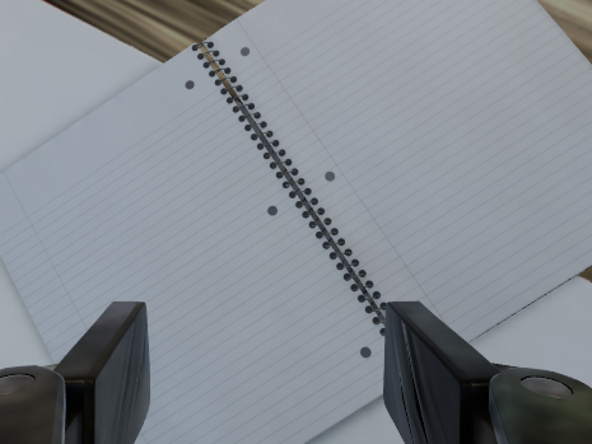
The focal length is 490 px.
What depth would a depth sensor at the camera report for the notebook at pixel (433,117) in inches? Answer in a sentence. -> From the look of it, the notebook at pixel (433,117) is 13.1 inches from the camera.
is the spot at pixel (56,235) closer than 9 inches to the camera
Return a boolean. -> false
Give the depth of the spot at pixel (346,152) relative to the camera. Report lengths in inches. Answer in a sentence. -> In this image, the depth of the spot at pixel (346,152) is roughly 13.1 inches.
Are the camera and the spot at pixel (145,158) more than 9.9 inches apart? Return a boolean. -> true
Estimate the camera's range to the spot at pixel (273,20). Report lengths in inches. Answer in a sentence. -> From where the picture was taken, the spot at pixel (273,20) is about 13.6 inches away.
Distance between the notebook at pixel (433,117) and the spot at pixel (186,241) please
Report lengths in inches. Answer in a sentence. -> The distance separating the notebook at pixel (433,117) and the spot at pixel (186,241) is roughly 7.3 inches.
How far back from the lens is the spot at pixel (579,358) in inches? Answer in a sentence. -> The spot at pixel (579,358) has a depth from the camera of 12.5 inches.
